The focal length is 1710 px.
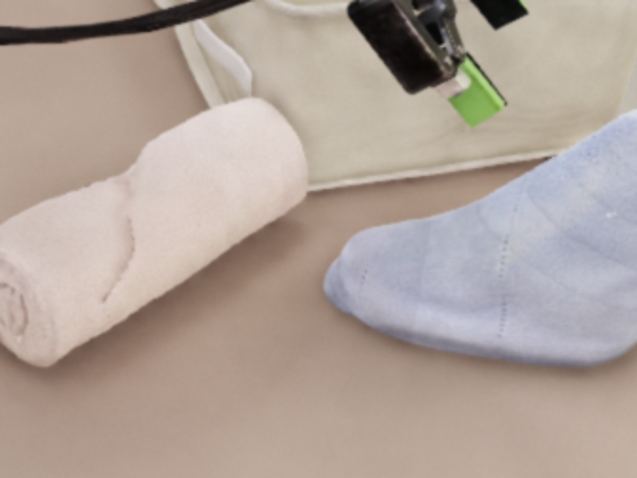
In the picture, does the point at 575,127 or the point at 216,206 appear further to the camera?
the point at 575,127

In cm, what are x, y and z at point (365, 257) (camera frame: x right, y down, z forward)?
(2.9, 1.2, 105.1)

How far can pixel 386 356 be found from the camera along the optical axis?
1.045 meters

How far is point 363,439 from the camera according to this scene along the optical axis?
3.252ft

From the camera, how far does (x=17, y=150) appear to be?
116.5 centimetres

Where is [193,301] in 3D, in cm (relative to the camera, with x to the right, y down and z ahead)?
(-7.6, 3.8, 106.7)

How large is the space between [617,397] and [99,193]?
333mm

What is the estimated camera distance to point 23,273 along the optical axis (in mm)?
967

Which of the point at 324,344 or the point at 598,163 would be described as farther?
the point at 324,344

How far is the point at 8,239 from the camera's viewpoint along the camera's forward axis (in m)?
0.977

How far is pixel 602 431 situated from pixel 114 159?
0.381 meters

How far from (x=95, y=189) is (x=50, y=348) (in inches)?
4.00

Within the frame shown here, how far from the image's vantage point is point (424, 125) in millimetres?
1156

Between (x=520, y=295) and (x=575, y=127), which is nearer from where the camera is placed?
(x=520, y=295)

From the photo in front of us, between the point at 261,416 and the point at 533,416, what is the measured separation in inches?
6.36

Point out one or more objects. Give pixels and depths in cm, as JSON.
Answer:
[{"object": "blue towel", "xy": [602, 214], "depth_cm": 97.0}, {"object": "pink rolled towel", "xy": [34, 273], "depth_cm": 96.2}]

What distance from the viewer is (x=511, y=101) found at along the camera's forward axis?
3.830ft

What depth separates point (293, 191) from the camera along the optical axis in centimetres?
109.6
